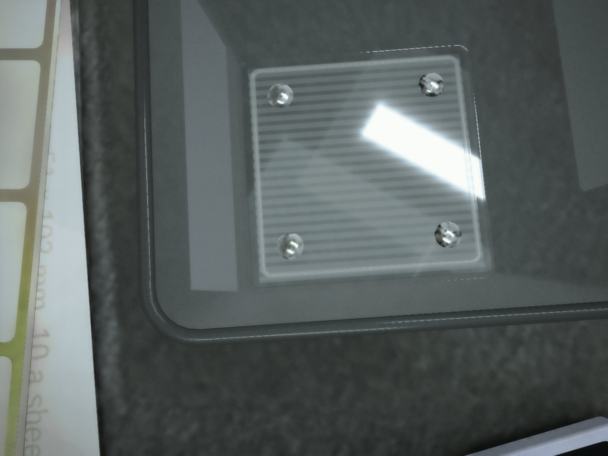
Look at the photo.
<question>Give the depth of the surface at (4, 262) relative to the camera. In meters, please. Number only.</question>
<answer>0.169</answer>
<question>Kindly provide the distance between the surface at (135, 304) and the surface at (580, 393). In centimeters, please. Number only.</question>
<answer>14.7</answer>
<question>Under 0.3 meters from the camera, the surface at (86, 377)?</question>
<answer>yes</answer>
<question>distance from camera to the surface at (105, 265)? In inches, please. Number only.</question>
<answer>6.7</answer>
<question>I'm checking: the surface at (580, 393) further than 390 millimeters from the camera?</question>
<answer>no</answer>
